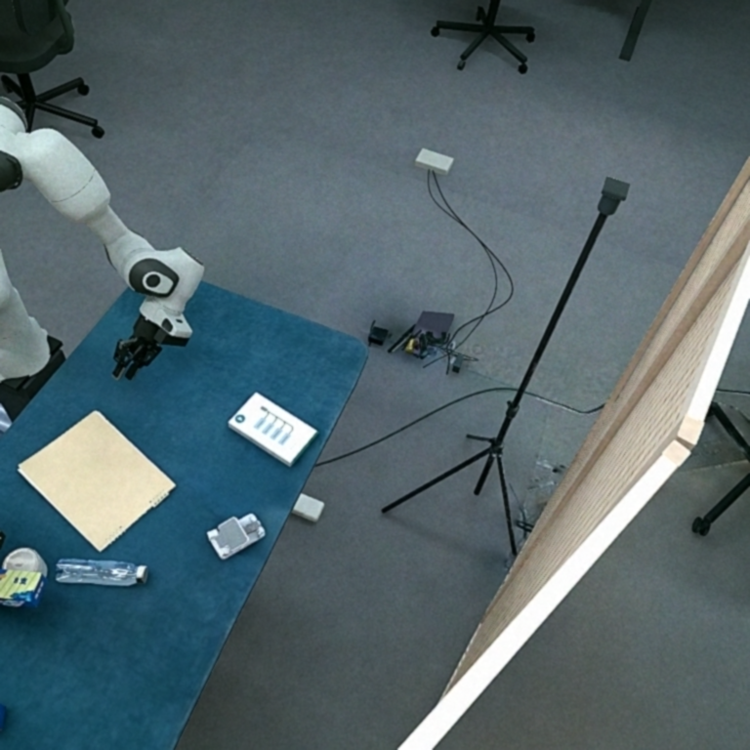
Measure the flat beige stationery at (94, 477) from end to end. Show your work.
Real span: about 21.9 cm
Endpoints: (60, 512), (130, 442)
Span in pixels = sqrt((130 - 60)^2 + (512 - 442)^2) = 99 px
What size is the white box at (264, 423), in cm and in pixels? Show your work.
Real span: about 19.4 cm
Endpoints: (241, 408), (304, 449)
Span in pixels = sqrt((304 - 241)^2 + (449 - 408)^2) = 75 px
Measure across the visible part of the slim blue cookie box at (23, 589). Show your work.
Real span: about 6.4 cm
Endpoints: (23, 571), (23, 606)
Span in pixels = 606 - 571 = 35 px
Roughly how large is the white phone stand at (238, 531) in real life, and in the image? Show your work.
Real span: about 11.1 cm
Endpoints: (213, 546), (258, 520)
Span in pixels = sqrt((258 - 213)^2 + (546 - 520)^2) = 52 px
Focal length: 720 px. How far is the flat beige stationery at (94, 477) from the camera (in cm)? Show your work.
Distance = focal length * real span / span in pixels = 720 * 21.9 / 99 = 159.3 cm
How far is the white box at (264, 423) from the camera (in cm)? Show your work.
Distance = focal length * real span / span in pixels = 720 * 19.4 / 75 = 186.2 cm
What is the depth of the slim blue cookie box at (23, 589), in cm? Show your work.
Distance = focal length * real span / span in pixels = 720 * 6.4 / 35 = 131.7 cm
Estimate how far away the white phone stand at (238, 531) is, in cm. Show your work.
Distance = focal length * real span / span in pixels = 720 * 11.1 / 52 = 153.7 cm
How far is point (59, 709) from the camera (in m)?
1.386
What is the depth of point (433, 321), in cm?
298.1
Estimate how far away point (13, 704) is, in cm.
138.3
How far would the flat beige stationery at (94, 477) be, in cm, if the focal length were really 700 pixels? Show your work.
Distance = focal length * real span / span in pixels = 700 * 21.9 / 99 = 154.8 cm
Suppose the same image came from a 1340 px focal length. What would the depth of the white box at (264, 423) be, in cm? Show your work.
Distance = focal length * real span / span in pixels = 1340 * 19.4 / 75 = 346.6 cm
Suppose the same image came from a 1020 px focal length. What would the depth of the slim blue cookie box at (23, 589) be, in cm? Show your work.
Distance = focal length * real span / span in pixels = 1020 * 6.4 / 35 = 186.5 cm
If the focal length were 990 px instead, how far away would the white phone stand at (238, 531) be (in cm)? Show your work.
Distance = focal length * real span / span in pixels = 990 * 11.1 / 52 = 211.3 cm
